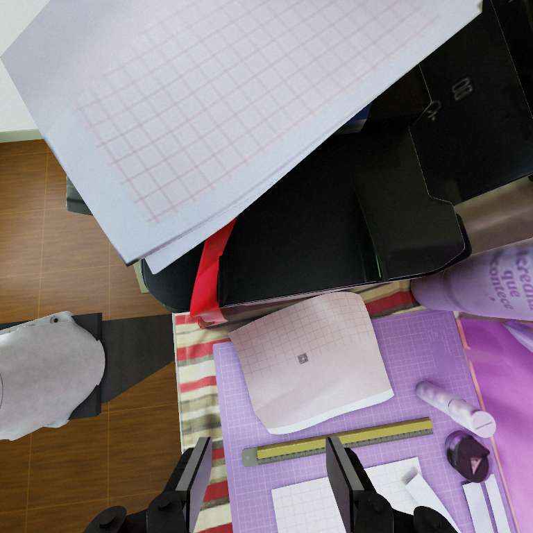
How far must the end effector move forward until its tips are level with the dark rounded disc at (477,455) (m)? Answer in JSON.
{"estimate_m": 0.240}

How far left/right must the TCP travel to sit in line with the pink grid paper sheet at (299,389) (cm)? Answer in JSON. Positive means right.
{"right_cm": 5.5}

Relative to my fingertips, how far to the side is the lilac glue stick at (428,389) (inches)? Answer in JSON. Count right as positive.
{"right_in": 10.4}

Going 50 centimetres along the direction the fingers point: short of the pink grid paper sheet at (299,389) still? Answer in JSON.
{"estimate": false}

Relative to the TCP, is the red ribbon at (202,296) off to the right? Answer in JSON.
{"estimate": false}

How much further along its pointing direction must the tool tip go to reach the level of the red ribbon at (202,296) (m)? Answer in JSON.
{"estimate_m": 0.057}

